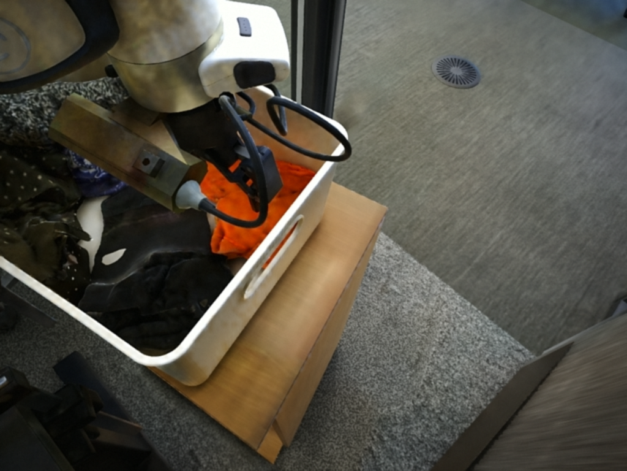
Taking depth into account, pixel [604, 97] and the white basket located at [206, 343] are 209 cm apart.
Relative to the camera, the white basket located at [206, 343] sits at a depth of 35 cm.
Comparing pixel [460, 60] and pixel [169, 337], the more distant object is pixel [460, 60].
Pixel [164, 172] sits 28 cm from the camera.
